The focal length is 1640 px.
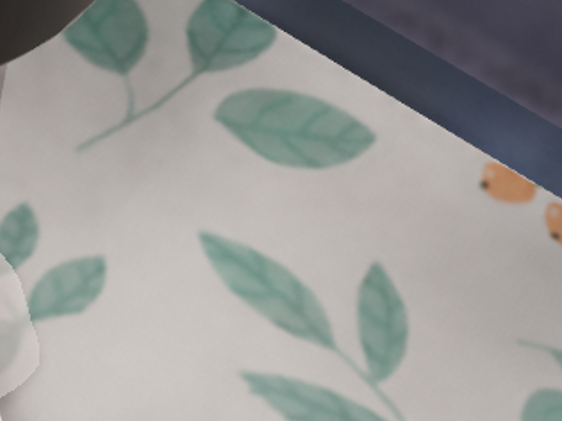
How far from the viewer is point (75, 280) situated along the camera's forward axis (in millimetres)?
434

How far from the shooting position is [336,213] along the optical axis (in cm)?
46.4

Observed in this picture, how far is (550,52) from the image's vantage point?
678 millimetres

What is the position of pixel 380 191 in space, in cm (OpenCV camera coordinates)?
(2.9, -0.5, 47.2)

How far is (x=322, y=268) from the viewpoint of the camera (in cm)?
45.3

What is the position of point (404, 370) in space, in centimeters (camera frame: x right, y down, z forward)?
(3.3, 4.3, 44.2)

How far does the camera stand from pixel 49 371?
418 mm

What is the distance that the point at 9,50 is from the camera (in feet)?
0.63

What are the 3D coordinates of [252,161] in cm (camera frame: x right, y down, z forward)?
(-0.8, -1.4, 46.7)

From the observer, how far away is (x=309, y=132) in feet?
1.57

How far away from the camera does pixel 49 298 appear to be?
0.43m

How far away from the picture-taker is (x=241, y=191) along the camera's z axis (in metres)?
0.46
